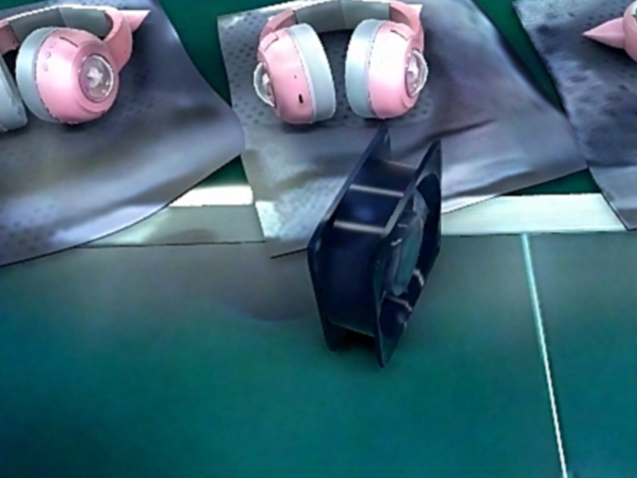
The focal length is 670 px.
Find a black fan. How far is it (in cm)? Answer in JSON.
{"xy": [392, 257], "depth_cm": 44.2}
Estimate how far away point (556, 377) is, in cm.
47.5
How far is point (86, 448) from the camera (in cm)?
45.5
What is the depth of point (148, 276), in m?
0.545
